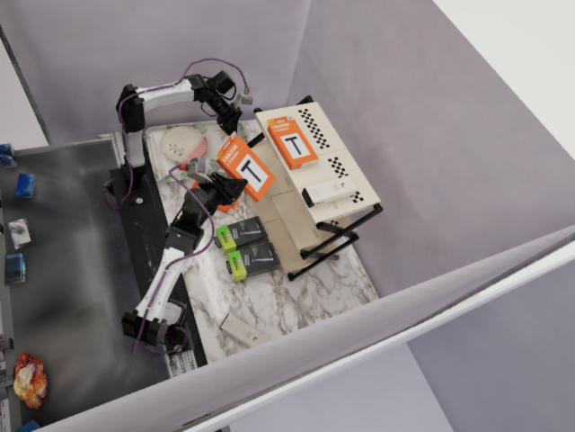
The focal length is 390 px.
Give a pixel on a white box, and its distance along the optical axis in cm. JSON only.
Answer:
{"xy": [316, 199], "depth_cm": 116.2}

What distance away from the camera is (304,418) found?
1.285 meters

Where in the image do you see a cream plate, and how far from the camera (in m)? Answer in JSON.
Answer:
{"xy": [181, 148], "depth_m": 1.719}

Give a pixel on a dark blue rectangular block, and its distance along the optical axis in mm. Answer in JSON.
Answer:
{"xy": [16, 263], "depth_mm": 1322}

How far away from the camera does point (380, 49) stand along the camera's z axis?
4.022 ft

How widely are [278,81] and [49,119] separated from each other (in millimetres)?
970

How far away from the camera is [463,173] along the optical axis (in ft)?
3.445

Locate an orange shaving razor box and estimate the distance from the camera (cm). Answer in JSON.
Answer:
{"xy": [257, 175], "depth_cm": 116.2}

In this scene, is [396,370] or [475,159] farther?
[396,370]

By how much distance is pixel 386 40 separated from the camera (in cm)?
119.1

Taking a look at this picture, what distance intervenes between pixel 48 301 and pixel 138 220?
0.409 m

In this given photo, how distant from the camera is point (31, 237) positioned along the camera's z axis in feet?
4.559

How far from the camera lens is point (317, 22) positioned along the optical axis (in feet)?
4.969

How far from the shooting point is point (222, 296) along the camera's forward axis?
4.704 ft

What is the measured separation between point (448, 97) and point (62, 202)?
1.394 metres

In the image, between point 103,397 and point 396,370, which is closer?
point 103,397

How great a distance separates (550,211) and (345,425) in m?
0.923

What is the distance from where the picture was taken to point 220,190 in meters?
1.051

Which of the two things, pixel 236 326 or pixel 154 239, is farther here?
pixel 154 239

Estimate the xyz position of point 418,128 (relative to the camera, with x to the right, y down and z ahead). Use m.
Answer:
(0.392, -0.262, 1.161)

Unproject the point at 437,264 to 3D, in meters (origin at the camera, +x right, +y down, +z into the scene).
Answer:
(0.475, 0.152, 1.223)
